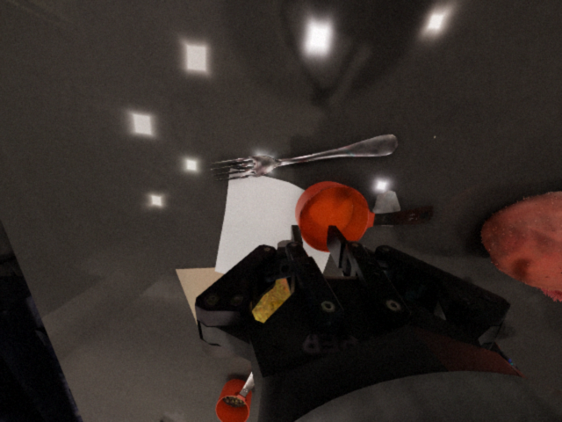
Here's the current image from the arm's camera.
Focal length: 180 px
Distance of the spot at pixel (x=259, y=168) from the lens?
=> Somewhere near 21.9 centimetres.
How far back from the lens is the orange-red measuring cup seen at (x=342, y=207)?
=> Looks like 21.3 centimetres.
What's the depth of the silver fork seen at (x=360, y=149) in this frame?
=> Around 19.4 centimetres.
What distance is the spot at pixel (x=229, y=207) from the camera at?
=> Looks like 24.3 centimetres.
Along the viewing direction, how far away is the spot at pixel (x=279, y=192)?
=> That's 22.5 centimetres.
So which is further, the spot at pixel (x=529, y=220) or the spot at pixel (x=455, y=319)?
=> I'd go with the spot at pixel (x=529, y=220).
